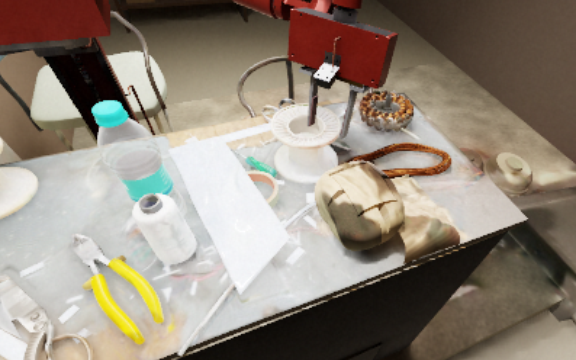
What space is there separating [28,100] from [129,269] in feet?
5.698

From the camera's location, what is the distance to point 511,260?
142.4 centimetres

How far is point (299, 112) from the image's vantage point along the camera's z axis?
2.188 ft

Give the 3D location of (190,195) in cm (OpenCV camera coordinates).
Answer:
(-16.9, 3.3, 62.9)

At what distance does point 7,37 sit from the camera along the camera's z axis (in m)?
0.755

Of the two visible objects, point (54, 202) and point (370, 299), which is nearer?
point (370, 299)

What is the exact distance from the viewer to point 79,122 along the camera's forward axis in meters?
1.411

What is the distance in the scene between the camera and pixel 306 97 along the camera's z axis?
2472 millimetres

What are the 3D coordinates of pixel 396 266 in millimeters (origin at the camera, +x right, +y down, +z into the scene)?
(192, 149, 512)

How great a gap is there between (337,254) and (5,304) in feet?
1.599

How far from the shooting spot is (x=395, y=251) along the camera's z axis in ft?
1.744

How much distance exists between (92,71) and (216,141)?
614mm

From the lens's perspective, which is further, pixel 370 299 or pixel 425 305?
pixel 425 305

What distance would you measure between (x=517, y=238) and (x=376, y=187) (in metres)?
1.494

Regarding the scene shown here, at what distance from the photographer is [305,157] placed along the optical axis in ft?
2.118

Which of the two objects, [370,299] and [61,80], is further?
[61,80]

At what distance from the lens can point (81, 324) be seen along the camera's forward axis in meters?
0.488
